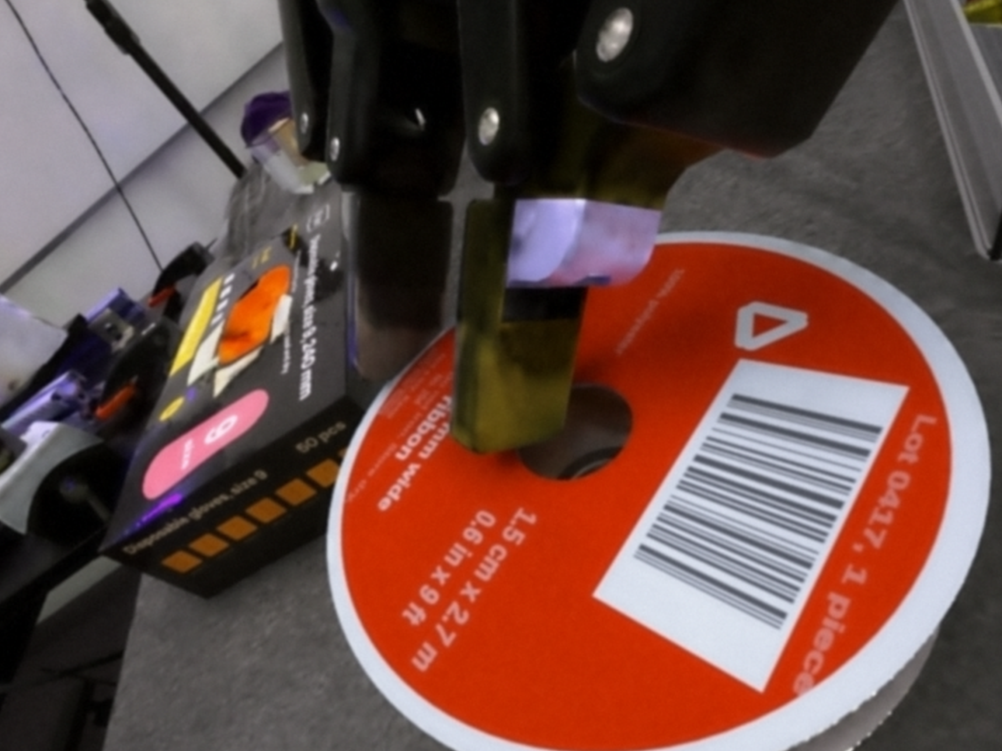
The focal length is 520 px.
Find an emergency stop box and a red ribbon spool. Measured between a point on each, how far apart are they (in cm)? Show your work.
Emergency stop box: pixel (39, 468), depth ≈ 37.5 cm
Red ribbon spool: pixel (814, 577), depth ≈ 5.9 cm
Offset across the image ≈ 34.0 cm
Depth offset = 37.5 - 5.9 = 31.6 cm
Distance = √(offset across the image² + depth offset²) = √(34.0² + 31.6²) = 46.4 cm
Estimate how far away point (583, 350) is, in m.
0.097
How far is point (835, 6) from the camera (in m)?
0.047
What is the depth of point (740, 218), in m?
0.218
